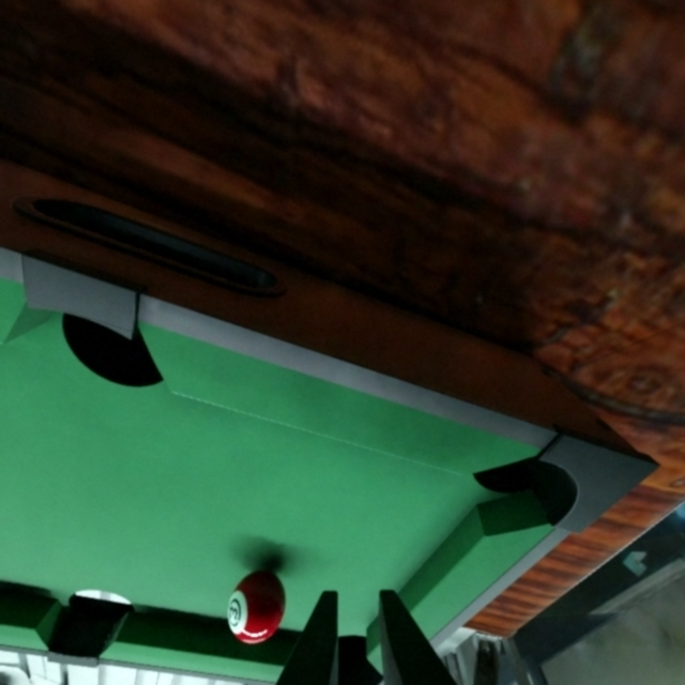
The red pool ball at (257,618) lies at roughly 12.9 cm from the camera.
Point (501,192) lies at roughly 12.9 cm from the camera.
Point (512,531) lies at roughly 11.9 cm from the camera.
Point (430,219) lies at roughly 13.3 cm from the camera.
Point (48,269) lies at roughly 7.0 cm from the camera.
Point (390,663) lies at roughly 6.3 cm from the camera.
